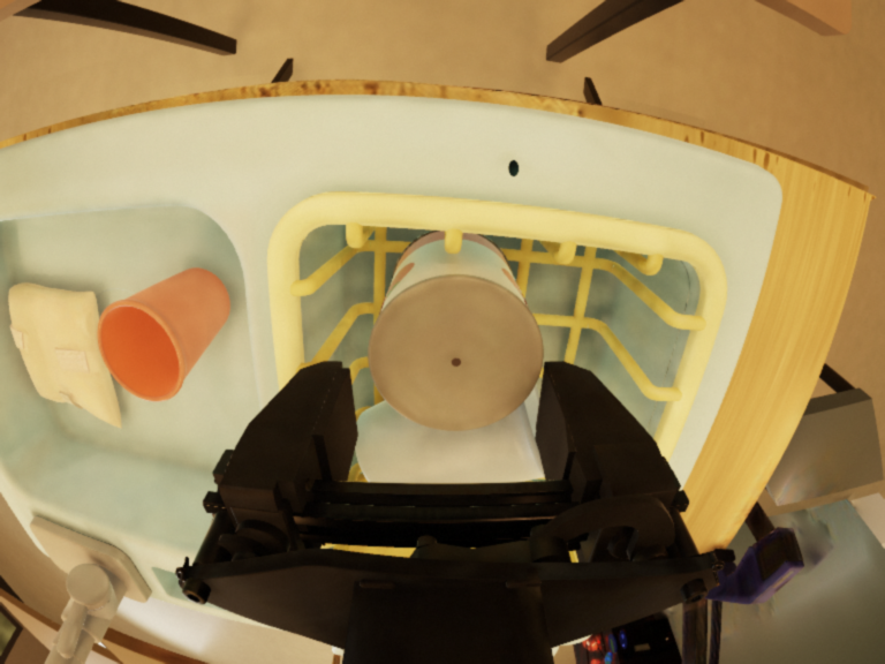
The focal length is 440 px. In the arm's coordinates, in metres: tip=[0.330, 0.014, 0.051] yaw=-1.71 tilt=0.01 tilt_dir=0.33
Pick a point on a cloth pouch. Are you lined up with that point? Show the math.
Cloth pouch: at (61, 336)
Where the gripper would land: (446, 318)
Offset right in the image ≈ -0.198 m
Offset up in the image ≈ -0.007 m
Image right, in the arm's axes = (cos(yaw), sin(yaw)) = (cos(-1.71), sin(-1.71)) = (-0.139, -0.990)
Image up, in the arm's axes = (-sin(yaw), cos(yaw)) = (0.990, -0.139)
Move = offset right · image right + offset up · image up = -0.198 · (-0.139, -0.990) + (-0.007) · (0.990, -0.139) = (0.021, 0.197) m
Target = tip + move = (0.330, 0.014) + (0.021, 0.197) = (0.351, 0.211) m
Distance to move = √(0.021² + 0.197²) = 0.198 m
Lined up (within 0.02 m)? 0.198 ≥ 0.02, so no
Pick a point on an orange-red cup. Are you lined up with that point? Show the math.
Orange-red cup: at (175, 315)
Where the gripper would land: (446, 318)
Offset right in the image ≈ -0.096 m
Offset up in the image ≈ 0.015 m
Image right, in the arm's axes = (cos(yaw), sin(yaw)) = (cos(-1.71), sin(-1.71)) = (-0.139, -0.990)
Image up, in the arm's axes = (-sin(yaw), cos(yaw)) = (0.990, -0.139)
Move = offset right · image right + offset up · image up = -0.096 · (-0.139, -0.990) + 0.015 · (0.990, -0.139) = (0.028, 0.093) m
Target = tip + move = (0.330, 0.014) + (0.028, 0.093) = (0.358, 0.107) m
Distance to move = √(0.028² + 0.093²) = 0.097 m
Lined up (within 0.02 m)? 0.097 ≥ 0.02, so no
